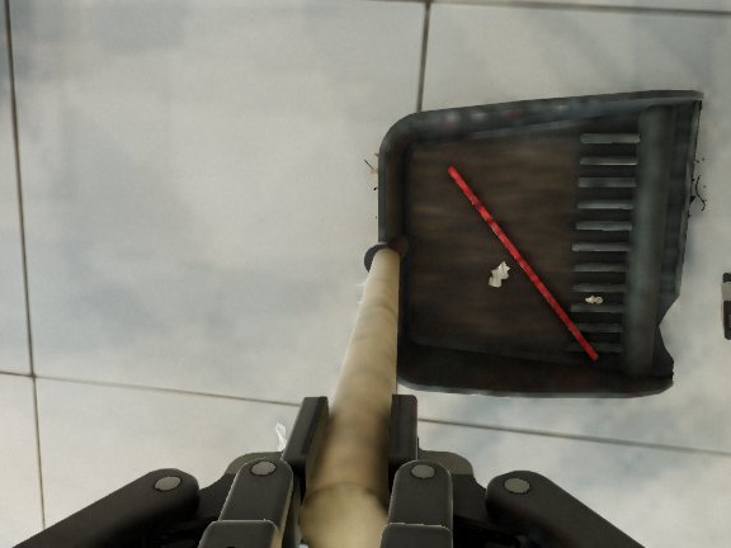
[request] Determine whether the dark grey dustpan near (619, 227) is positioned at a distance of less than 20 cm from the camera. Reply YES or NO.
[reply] NO
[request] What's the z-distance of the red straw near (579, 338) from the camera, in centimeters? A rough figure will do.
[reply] I'd say 50 cm.
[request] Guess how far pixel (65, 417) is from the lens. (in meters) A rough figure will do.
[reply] The camera is 0.64 m from pixel (65, 417).
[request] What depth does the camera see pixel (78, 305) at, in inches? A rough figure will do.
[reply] Pixel (78, 305) sits about 24 in away.
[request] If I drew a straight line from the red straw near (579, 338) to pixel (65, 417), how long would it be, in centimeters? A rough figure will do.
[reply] approx 55 cm
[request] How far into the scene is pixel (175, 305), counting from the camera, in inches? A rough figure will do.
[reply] Around 23 in.
